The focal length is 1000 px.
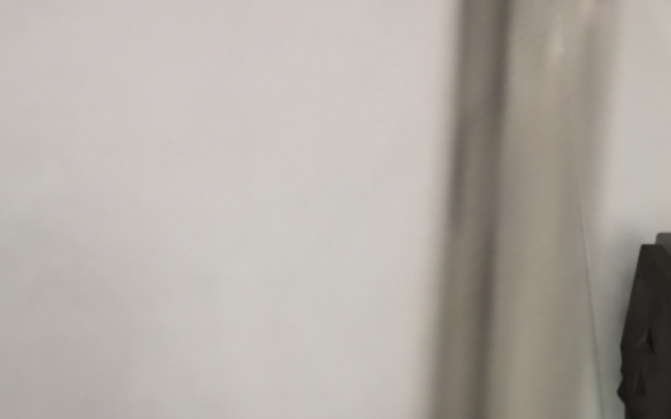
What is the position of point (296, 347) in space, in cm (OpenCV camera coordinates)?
(-0.5, 1.6, 11.8)

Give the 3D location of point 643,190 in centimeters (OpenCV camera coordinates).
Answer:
(3.9, -0.2, 12.7)

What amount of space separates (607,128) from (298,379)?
0.168 ft

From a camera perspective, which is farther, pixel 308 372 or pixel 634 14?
pixel 634 14

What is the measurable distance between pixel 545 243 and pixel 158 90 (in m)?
0.052

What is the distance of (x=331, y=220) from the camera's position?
124 millimetres

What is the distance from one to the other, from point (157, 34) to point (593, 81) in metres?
0.057

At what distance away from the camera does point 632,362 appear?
114 mm

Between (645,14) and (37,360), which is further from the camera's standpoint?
(645,14)

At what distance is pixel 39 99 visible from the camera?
0.413 feet

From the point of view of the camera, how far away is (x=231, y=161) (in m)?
0.126

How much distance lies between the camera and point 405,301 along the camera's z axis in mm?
121

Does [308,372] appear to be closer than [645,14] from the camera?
Yes

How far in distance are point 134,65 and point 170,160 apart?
14 mm

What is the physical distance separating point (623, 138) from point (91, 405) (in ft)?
0.243

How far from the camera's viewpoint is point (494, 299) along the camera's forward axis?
12.0 centimetres

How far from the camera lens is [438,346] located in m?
0.119

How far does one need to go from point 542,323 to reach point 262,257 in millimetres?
34

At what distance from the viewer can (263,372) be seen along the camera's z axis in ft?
0.381

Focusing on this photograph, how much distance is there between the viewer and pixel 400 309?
12.1 cm

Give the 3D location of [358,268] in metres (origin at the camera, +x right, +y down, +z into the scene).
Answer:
(0.003, 0.007, 0.122)
